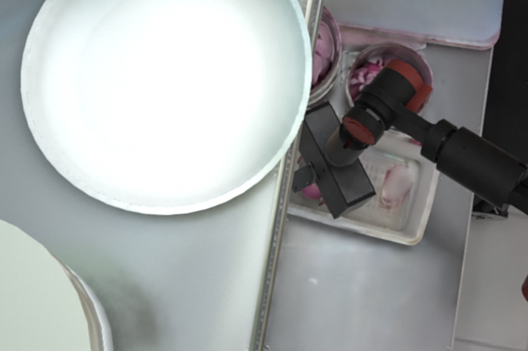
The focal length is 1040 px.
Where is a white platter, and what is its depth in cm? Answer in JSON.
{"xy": [151, 40], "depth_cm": 82.2}
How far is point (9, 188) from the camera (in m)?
0.807
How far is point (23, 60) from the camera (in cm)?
79.9
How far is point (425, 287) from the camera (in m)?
1.525
